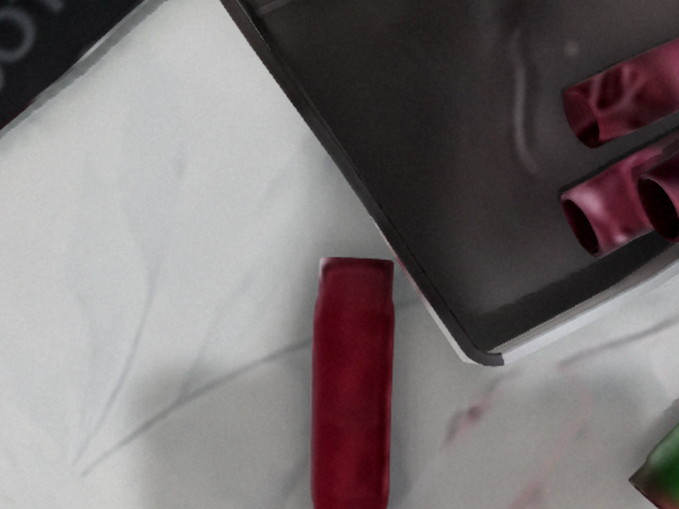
* **the red thread spool near <348, 444> or the spot at pixel <134, 504> in front:** The red thread spool near <348, 444>
* **line length the red thread spool near <348, 444> to the spot at pixel <134, 504>:** 58 millimetres
* **range the spot at pixel <0, 256> to the spot at pixel <239, 346>:** 65 millimetres
* **the spot at pixel <203, 68> distance from the spot at pixel <385, 251>:** 58 millimetres
